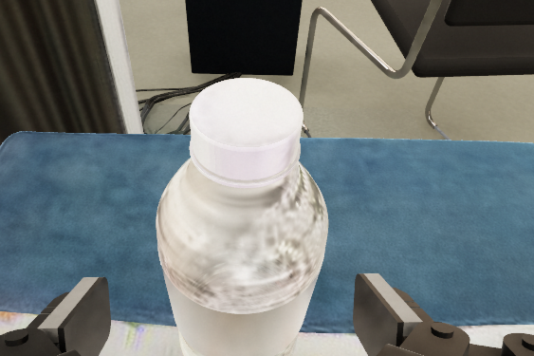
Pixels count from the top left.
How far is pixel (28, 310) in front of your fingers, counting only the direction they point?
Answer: 14.1 cm
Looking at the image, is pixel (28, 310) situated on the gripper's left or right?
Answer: left
